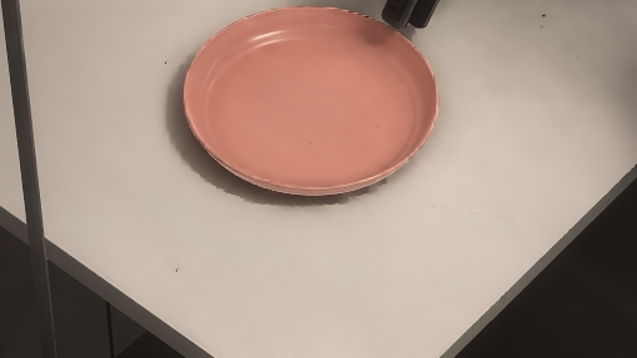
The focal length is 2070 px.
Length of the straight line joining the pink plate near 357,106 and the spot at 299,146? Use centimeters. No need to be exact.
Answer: 6
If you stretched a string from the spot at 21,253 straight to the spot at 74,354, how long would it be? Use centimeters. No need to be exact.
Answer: 23
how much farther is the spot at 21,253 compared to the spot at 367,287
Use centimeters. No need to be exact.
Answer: 62
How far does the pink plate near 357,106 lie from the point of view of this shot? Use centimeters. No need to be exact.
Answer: 163
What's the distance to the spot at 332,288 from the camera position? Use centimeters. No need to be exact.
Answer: 151
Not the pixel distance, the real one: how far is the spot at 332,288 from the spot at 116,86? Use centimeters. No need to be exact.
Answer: 27
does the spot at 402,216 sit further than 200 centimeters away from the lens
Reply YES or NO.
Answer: NO
